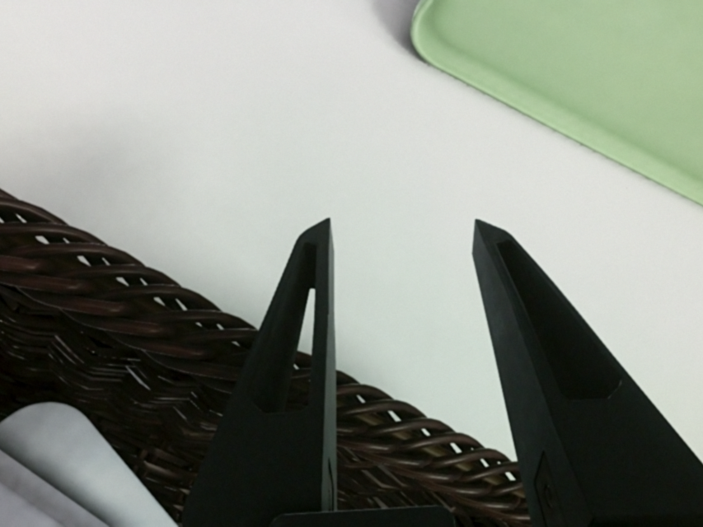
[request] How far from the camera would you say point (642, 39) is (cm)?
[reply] 29.5
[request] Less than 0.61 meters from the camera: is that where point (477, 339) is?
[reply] yes
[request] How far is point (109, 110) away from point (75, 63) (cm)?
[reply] 2.3
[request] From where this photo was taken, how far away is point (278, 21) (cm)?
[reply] 28.4
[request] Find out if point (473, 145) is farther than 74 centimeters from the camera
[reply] no
